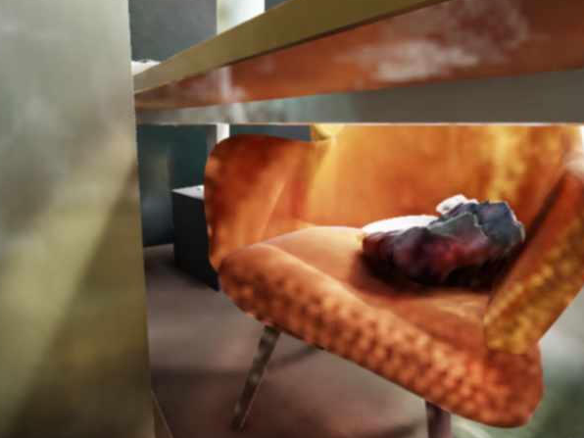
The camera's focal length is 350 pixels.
Compute the depth of the dark cloth located at [463, 246] in camera coordinates. In cm, please. Roughly is fine. Say it as you would aloud.

Fifty-three centimetres.

Quick one: the spot at [13, 190] nearer the lens than the spot at [362, 304]? (Y/N)

Y.

Seen from the camera, which is farther off, the spot at [10, 349] or the spot at [322, 202]?

The spot at [322, 202].

Find out if the spot at [193, 164] is farther than 500 centimetres from the camera
(Y/N)

N.

How far is the dark cloth located at [463, 246] to the spot at [193, 164] in cm? Roughly is fine. Say it as you would aloud.

One hundred seventy-five centimetres.

What is the depth value of the spot at [438, 395] in cm? Roughly is fine. Say it as you would aloud.

Forty-one centimetres.

Report the depth value at the spot at [103, 266]. In cm, please. Roughly is fine. Say it as you would aloud.

Thirty-seven centimetres.

Based on this photo, what's the distance between the spot at [13, 190] and the spot at [103, 266] in cm? Roughly is fine. Say it as you would aloud.

Eleven centimetres.

